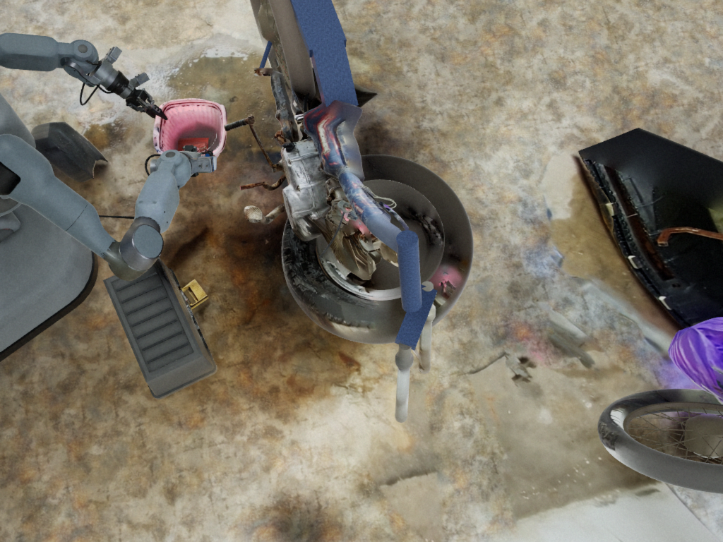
Prompt: Compare the motorcycle assembly located at [306, 166] with the spot at pixel [68, 176]: which one is closer to the camera?
Response: The motorcycle assembly located at [306, 166]

Prompt: please estimate depth for the kick start lever located at [232, 125]
Response: Approximately 2.33 meters

Prompt: Please give distance of the kick start lever located at [232, 125] from the motorcycle assembly located at [306, 166].
Response: Approximately 0.24 meters

Prompt: So which is further, the spot at pixel [352, 141] or the spot at pixel [190, 108]?
Response: The spot at pixel [190, 108]

Prompt: Now find how far the spot at pixel [190, 108] is from the dark gray box located at [159, 312].
Response: Approximately 0.68 meters

Prompt: I'd like to know the distance between the spot at pixel [161, 192] and the spot at pixel [137, 313].
Response: Approximately 0.41 meters

